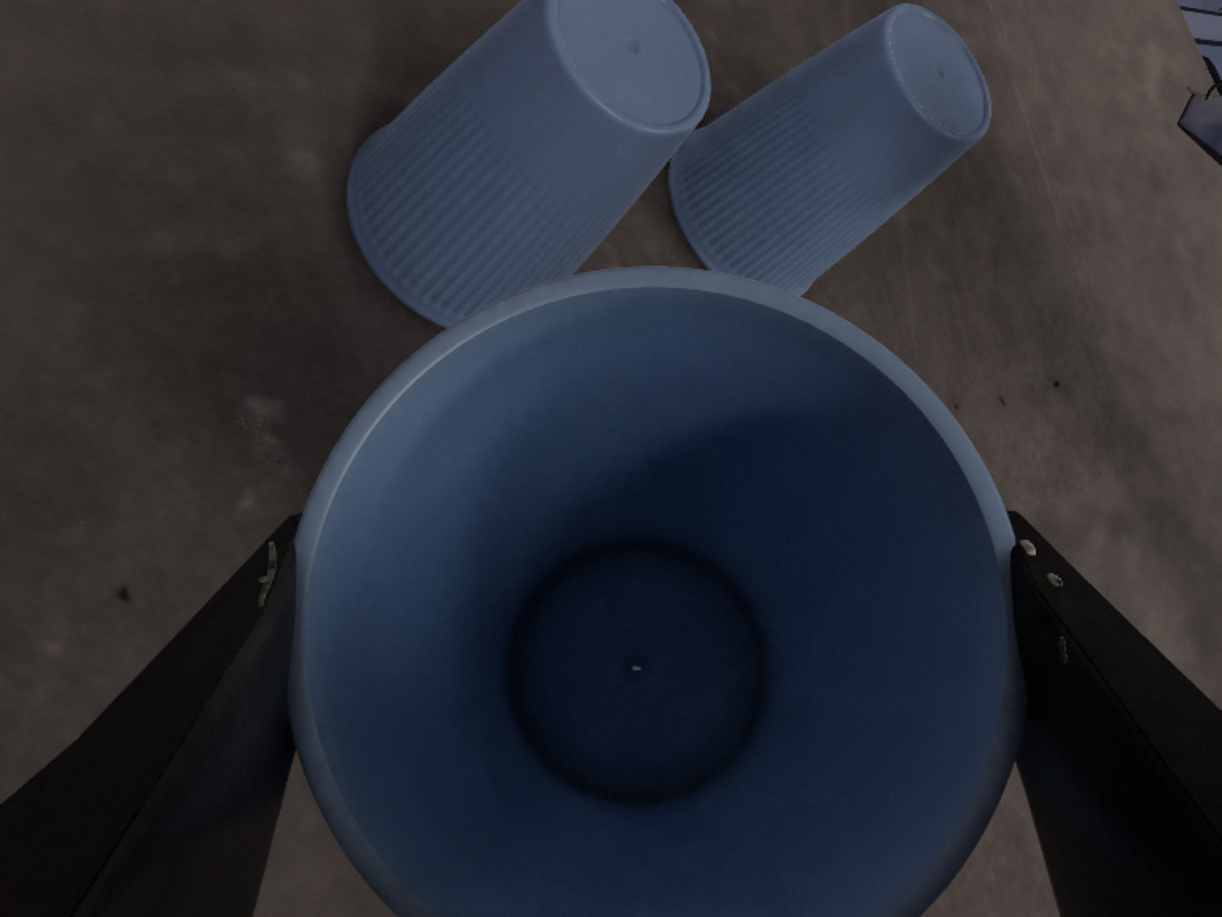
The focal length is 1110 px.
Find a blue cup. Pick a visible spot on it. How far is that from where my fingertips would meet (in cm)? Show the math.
Where the fingertips would meet: pixel (649, 545), depth ≈ 13.5 cm
Blue cup: pixel (562, 707), depth ≈ 22.1 cm
Forward = object depth - fingertip depth = 22.1 - 13.5 = 8.6 cm
Right of the fingertips ≈ -1.4 cm
Down from the fingertips ≈ 3.9 cm
Distance = sqrt(forward^2 + right^2 + down^2) = sqrt(8.6^2 + (-1.4)^2 + 3.9^2) = 9.5 cm
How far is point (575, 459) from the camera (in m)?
0.18
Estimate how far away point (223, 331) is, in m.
0.33
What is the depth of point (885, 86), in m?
0.38
